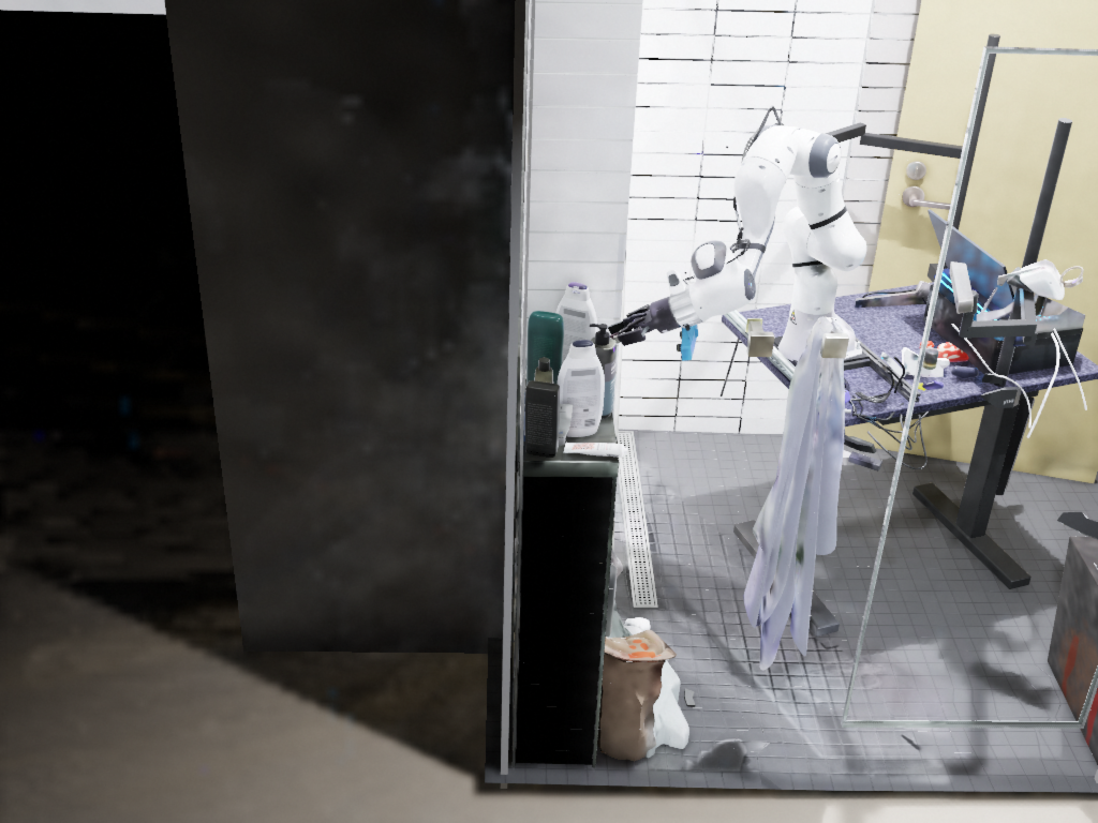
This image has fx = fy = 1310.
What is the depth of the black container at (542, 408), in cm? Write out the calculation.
True size ≈ 16.8 cm
Opposite edges: (542, 381), (542, 456)
Size in the image = 456 − 381 = 75 px
Distance from the camera = focal length × true size ÷ size in the image = 1310 × 16.8 ÷ 75 = 293.4 cm
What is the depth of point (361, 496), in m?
3.406
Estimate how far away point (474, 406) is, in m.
3.266
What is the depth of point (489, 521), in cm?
345.7
